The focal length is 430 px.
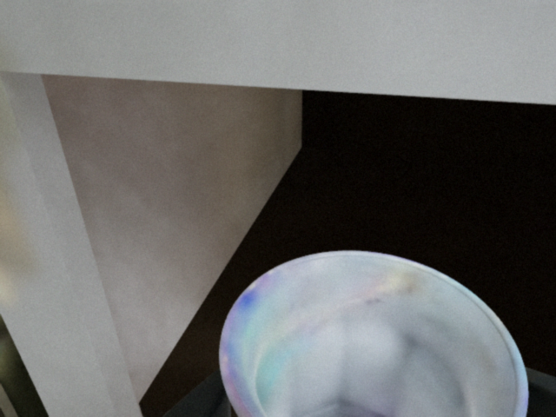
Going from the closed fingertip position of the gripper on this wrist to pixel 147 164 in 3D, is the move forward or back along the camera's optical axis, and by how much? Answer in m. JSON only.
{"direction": "forward", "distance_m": 0.181}

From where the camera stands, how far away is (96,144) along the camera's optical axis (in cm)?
26.7

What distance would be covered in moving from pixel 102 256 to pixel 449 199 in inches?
20.55

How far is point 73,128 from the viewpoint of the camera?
246 millimetres

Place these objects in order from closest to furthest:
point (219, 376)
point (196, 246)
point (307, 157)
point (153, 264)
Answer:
point (219, 376), point (153, 264), point (196, 246), point (307, 157)

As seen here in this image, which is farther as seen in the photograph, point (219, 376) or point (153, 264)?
point (153, 264)

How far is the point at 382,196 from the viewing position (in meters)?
0.656

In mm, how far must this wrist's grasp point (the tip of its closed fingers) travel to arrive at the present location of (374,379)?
32

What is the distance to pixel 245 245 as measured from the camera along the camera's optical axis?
551 millimetres

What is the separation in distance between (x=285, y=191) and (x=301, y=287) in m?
0.526

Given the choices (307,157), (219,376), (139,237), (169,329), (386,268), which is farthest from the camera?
(307,157)

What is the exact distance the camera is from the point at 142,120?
311 millimetres

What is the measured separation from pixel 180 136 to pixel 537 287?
1.357ft

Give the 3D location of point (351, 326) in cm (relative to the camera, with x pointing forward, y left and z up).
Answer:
(16.8, -2.9, -4.6)

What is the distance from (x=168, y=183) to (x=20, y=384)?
0.176 m

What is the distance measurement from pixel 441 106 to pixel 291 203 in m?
0.315

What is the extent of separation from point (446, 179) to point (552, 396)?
2.081 ft

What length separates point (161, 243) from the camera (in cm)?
35.9

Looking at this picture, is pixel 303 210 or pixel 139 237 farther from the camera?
pixel 303 210

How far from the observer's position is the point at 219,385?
0.127 meters

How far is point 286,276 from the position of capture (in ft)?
0.496

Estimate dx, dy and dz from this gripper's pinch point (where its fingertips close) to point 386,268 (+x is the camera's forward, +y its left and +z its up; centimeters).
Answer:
(1.2, -1.3, 3.8)

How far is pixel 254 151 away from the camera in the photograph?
561mm

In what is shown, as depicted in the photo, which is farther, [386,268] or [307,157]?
[307,157]

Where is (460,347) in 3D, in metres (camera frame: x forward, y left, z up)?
(0.135, -0.058, -0.044)

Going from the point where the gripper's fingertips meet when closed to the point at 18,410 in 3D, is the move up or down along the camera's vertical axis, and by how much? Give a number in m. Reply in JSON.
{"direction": "down", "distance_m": 0.075}

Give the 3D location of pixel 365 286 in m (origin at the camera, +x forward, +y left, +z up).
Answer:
(0.157, -0.032, -0.029)
